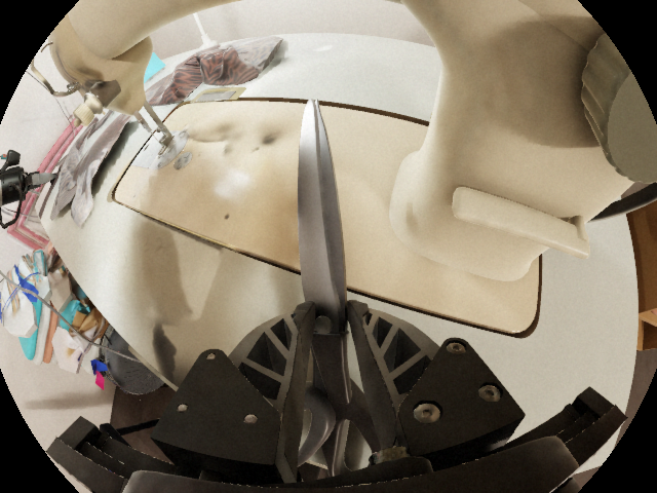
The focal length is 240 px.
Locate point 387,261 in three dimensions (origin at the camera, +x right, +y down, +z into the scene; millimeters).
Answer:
(41, 10, 162)

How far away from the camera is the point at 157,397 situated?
770mm

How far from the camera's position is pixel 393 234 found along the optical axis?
0.555 ft

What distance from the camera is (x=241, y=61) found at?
25.6cm

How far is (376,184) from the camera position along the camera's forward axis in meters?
0.19

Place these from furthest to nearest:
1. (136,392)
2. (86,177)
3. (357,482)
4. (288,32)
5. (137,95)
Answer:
(136,392), (288,32), (86,177), (137,95), (357,482)

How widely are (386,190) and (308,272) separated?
0.10m

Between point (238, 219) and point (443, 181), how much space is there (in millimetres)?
152

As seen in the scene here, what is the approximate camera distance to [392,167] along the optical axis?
0.19m

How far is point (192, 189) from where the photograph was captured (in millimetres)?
205

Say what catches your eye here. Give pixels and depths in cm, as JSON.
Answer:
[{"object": "scissors", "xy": [320, 237], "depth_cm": 11.7}, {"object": "patterned fabric strip", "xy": [78, 146], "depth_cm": 31.5}]

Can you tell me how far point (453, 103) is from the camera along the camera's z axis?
0.07m

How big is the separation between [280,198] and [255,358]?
0.467ft

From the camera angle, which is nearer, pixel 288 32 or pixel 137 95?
pixel 137 95

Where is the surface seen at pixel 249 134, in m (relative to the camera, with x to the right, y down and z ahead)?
(-0.082, -0.118, 0.225)

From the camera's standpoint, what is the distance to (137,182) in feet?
0.74

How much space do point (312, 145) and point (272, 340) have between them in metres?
0.10
